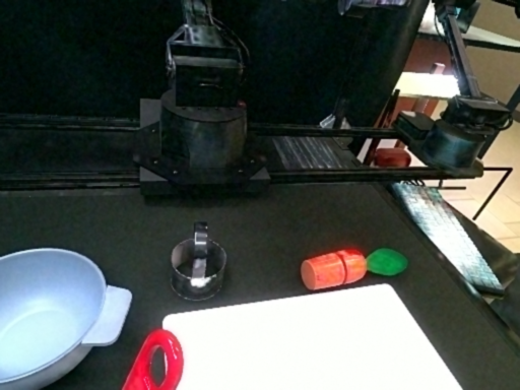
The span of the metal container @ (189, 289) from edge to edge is 6.1 centimetres.
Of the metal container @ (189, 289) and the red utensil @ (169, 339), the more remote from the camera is the metal container.
